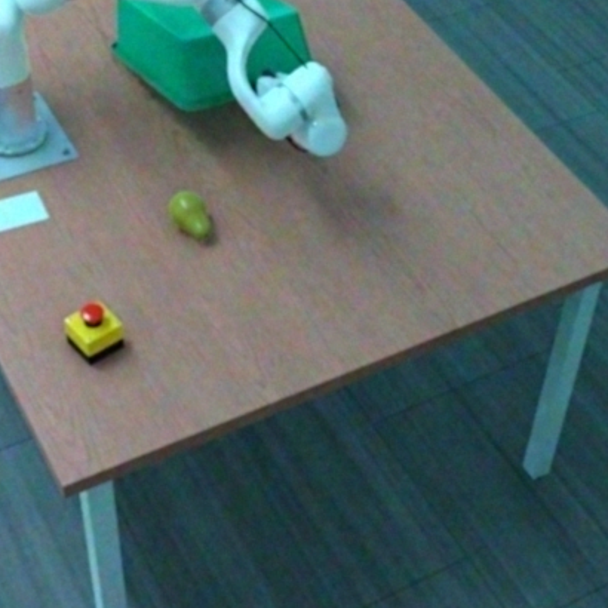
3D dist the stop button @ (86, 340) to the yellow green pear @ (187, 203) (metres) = 0.4
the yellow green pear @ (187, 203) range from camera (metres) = 2.4
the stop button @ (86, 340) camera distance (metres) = 2.2
